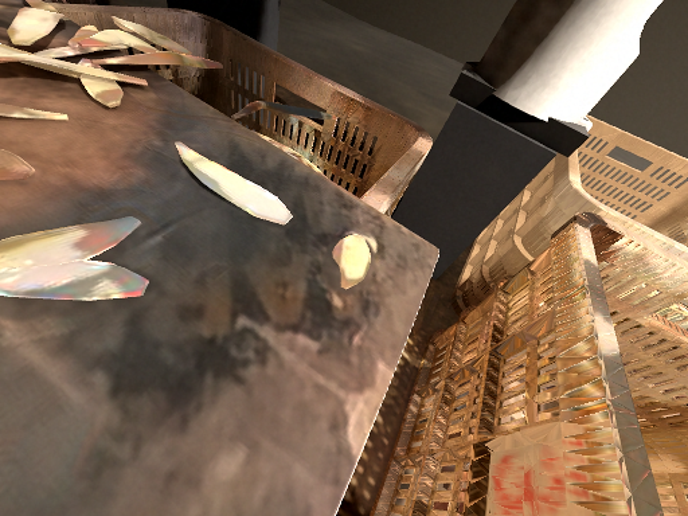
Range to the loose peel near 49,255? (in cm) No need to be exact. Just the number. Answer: 8
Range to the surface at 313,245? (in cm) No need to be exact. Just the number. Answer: 13
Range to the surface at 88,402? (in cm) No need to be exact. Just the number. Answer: 7
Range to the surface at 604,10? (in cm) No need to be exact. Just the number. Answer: 26
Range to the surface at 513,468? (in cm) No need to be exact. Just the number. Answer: 18
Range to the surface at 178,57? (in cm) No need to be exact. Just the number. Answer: 18
